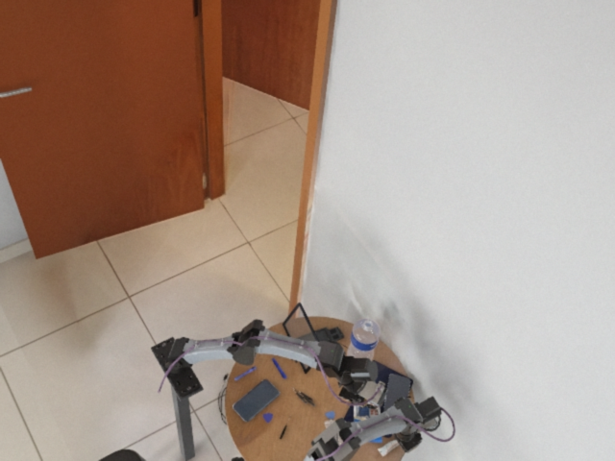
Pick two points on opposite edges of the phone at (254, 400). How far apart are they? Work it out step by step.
True size ≈ 14.5 cm
Edge pixels: (239, 414), (273, 385)
Size in pixels = sqrt((273 - 239)^2 + (414 - 385)^2) = 45 px
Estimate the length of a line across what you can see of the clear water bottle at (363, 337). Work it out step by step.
True size ≈ 8.4 cm
Edge pixels: (350, 335), (377, 341)
Size in pixels = sqrt((377 - 350)^2 + (341 - 335)^2) = 28 px
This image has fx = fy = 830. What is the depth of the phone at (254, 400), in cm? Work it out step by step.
Depth = focal length * true size / size in pixels = 830 * 14.5 / 45 = 267.4 cm
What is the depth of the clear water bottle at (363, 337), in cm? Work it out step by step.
Depth = focal length * true size / size in pixels = 830 * 8.4 / 28 = 249.0 cm
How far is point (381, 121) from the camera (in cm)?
219.8
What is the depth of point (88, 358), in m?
3.495
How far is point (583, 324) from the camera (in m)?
1.793
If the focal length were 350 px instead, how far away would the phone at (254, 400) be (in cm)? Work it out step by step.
Depth = focal length * true size / size in pixels = 350 * 14.5 / 45 = 112.8 cm
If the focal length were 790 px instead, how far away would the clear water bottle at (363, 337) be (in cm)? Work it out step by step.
Depth = focal length * true size / size in pixels = 790 * 8.4 / 28 = 237.0 cm
